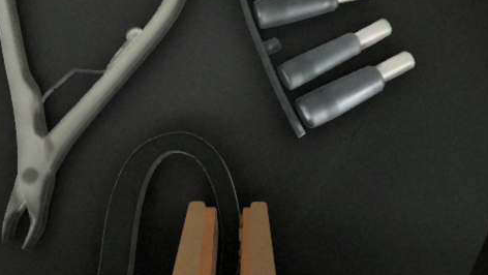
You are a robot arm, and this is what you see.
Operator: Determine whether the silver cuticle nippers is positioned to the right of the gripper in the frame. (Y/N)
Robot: N
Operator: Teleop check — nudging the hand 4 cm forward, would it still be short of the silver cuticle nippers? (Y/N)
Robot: N
